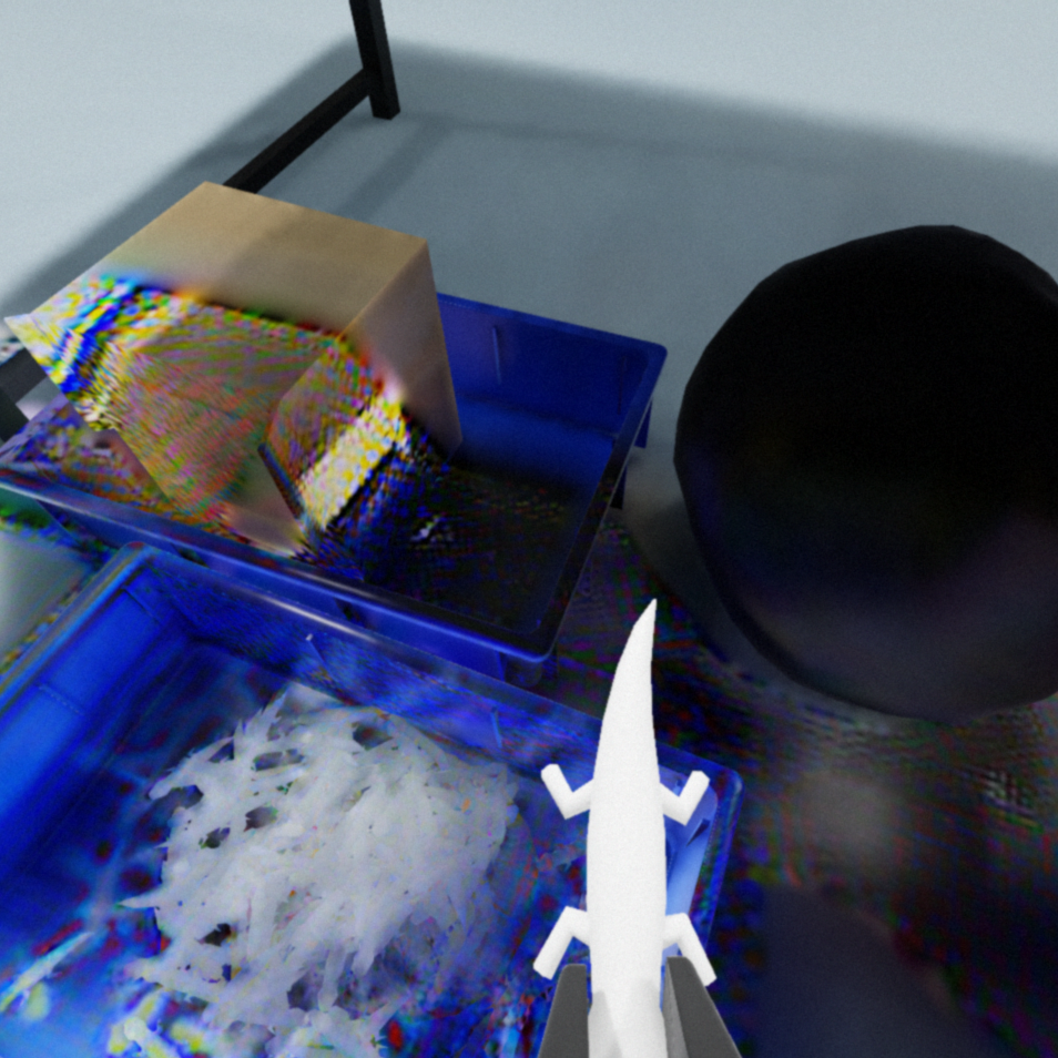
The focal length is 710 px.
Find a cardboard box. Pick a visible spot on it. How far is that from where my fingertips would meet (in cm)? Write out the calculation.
Where the fingertips would meet: pixel (624, 987), depth ~ 10.5 cm
Cardboard box: pixel (298, 440), depth ~ 61.1 cm
Forward = object depth - fingertip depth = 61.1 - 10.5 = 50.6 cm
Right of the fingertips ~ -24.3 cm
Down from the fingertips ~ -14.7 cm
Straight-line distance = sqrt(forward**2 + right**2 + down**2) = sqrt(50.6**2 + (-24.3)**2 + (-14.7)**2) = 58.0 cm
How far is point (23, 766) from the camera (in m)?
0.622
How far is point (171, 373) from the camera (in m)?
0.610
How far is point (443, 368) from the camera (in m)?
0.822
